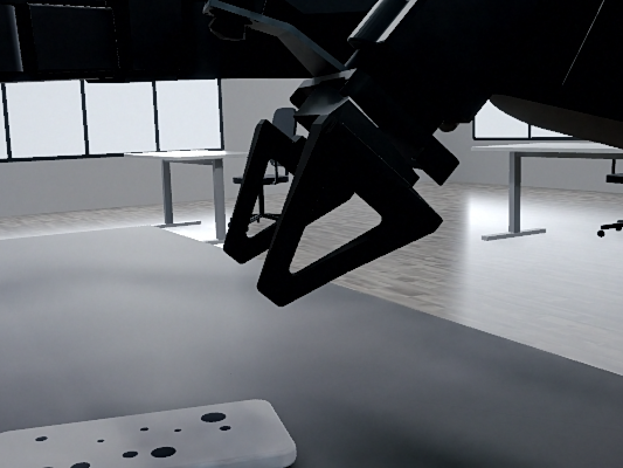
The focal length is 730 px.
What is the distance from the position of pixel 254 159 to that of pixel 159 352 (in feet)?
0.808

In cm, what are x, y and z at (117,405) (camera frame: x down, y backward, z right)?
(11.3, -48.0, -12.8)

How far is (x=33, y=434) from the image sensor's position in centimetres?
41.1

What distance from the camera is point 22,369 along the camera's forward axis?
1.838 feet

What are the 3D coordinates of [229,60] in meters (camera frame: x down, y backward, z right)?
(-0.200, -0.840, -0.094)

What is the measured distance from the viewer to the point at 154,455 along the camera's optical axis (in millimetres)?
380

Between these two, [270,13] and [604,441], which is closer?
[604,441]

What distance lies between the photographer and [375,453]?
40.0cm

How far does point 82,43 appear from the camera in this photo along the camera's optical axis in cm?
69.9

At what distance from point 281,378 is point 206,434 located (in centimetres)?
12.4

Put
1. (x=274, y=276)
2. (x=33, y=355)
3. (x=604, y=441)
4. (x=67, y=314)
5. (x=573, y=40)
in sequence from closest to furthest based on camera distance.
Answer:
(x=274, y=276)
(x=573, y=40)
(x=604, y=441)
(x=33, y=355)
(x=67, y=314)

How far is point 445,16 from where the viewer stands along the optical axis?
1.091 feet

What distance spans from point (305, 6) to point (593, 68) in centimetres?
46.6

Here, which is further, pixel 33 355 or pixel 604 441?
pixel 33 355

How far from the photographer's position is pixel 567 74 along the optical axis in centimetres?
35.1

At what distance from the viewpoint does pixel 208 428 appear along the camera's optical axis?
41.2cm

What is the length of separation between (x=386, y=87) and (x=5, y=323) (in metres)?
0.509

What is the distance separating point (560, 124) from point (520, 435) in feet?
0.574

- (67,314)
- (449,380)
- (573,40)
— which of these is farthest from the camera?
(67,314)

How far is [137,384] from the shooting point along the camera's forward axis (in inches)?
20.44

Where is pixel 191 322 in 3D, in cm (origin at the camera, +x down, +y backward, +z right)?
(8.3, -68.2, -11.3)

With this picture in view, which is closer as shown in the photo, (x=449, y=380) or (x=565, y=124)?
(x=565, y=124)

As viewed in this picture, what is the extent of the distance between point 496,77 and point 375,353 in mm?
285
